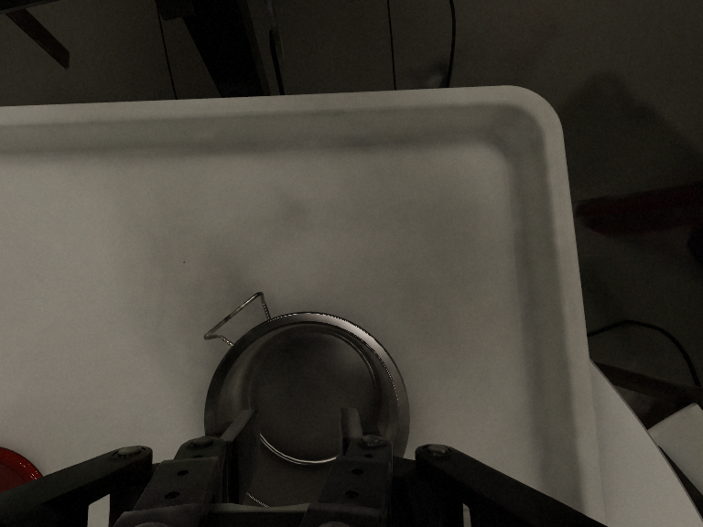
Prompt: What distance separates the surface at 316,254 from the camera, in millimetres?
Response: 235 mm

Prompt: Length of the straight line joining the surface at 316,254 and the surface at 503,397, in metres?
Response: 0.144 m

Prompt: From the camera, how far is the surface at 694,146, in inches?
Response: 42.0 in

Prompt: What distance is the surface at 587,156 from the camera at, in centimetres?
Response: 104.6 cm

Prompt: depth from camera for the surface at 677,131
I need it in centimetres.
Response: 107.0 cm

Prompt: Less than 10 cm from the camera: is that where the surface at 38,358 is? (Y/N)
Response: N

